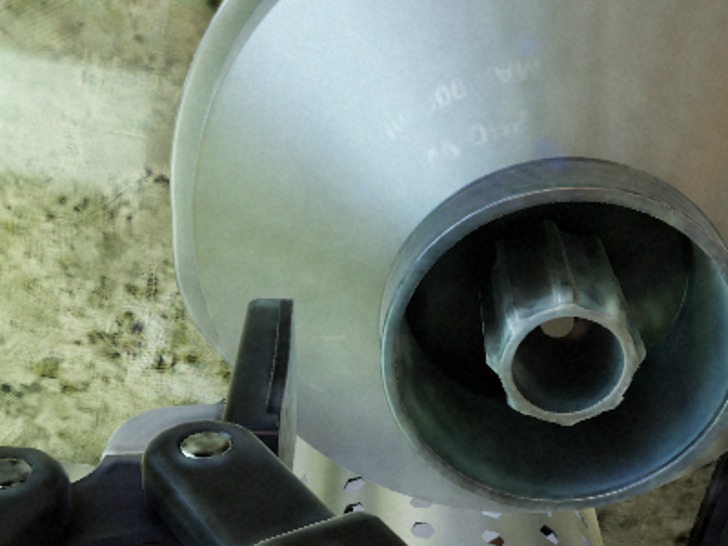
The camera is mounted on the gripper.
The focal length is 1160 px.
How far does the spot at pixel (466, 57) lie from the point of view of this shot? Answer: 178 mm.
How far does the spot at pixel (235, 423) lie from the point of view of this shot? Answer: 124 mm.
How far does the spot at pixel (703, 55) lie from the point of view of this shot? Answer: 180 mm.
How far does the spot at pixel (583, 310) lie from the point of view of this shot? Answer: 167 mm.
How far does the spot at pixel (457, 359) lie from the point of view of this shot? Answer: 204 mm.
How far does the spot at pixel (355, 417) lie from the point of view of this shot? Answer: 208 mm.
